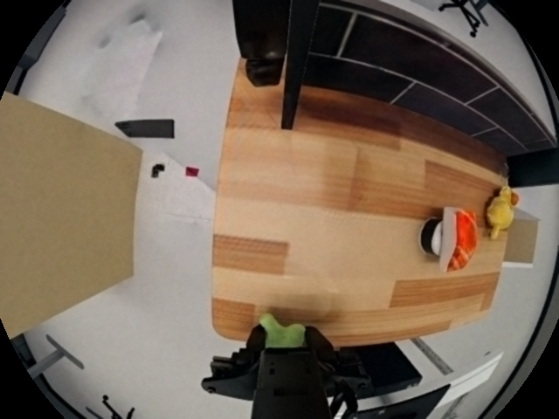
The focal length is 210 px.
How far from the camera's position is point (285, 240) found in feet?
0.553

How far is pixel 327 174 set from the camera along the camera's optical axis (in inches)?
6.57

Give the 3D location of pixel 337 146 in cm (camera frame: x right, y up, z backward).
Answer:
(5.0, 5.4, -16.6)

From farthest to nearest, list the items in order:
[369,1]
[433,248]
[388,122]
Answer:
[388,122]
[433,248]
[369,1]

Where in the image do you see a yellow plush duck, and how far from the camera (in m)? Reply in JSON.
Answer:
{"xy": [498, 211], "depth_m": 0.141}

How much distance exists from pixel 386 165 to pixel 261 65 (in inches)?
5.29

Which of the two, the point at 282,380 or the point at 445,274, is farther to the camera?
the point at 445,274

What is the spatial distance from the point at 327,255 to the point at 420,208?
0.342 ft

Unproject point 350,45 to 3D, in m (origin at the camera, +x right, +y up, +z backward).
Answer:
(0.047, 0.108, -0.101)

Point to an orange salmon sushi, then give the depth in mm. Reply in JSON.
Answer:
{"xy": [460, 221], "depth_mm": 118}

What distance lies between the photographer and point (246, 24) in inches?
2.48

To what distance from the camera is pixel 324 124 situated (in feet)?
0.544

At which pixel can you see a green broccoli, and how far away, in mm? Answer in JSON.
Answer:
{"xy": [293, 335], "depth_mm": 138}

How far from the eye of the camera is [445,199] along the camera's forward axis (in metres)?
0.168

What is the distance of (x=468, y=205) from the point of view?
0.550 ft

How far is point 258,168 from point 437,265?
0.207 m

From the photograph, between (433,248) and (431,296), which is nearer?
(433,248)

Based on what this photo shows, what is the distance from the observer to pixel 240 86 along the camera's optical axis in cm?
16.4

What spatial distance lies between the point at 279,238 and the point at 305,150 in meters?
0.076

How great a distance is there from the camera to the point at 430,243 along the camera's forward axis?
14.8 centimetres
